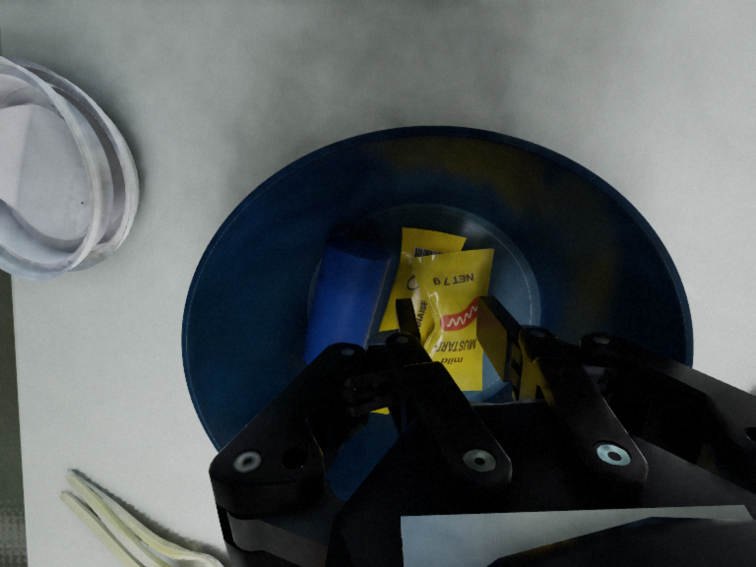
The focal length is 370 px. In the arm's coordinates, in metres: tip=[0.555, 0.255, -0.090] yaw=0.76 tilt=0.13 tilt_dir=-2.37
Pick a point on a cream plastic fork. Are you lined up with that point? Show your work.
Cream plastic fork: pixel (137, 551)
Spot straight below the gripper: (442, 313)
Error right in the picture ≈ -0.209 m
Error up in the picture ≈ -0.188 m
Picture right, in the arm's axes = (cos(yaw), sin(yaw)) = (cos(0.76), sin(0.76)) = (0.725, 0.689)
Picture up, in the arm's axes = (-sin(yaw), cos(yaw)) = (-0.689, 0.725)
Move = error right · picture right + error up · picture up = -0.209 · (0.725, 0.689) + (-0.188) · (-0.689, 0.725) = (-0.022, -0.280) m
Target = tip + move = (0.555, 0.255) + (-0.022, -0.280) = (0.533, -0.025) m
Length of the move = √((-0.022)² + (-0.280)²) = 0.281 m
Lined up (within 0.02 m)? 0.281 ≥ 0.02, so no
